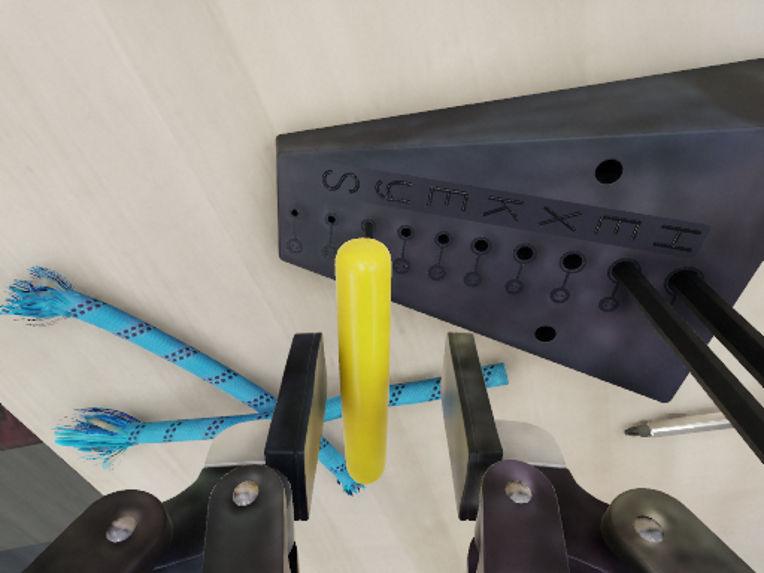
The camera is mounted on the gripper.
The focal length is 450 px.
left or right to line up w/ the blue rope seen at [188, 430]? For the blue rope seen at [188, 430], it's left.
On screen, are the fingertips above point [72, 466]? Yes.
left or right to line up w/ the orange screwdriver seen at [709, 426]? For the orange screwdriver seen at [709, 426], it's right.
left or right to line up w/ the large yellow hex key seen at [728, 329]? For the large yellow hex key seen at [728, 329], it's right.
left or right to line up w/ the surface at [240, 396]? For the surface at [240, 396], it's left.
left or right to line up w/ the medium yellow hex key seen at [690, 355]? For the medium yellow hex key seen at [690, 355], it's right.
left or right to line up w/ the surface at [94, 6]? For the surface at [94, 6], it's left.
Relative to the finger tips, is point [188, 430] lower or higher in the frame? Point [188, 430] is lower in the frame.
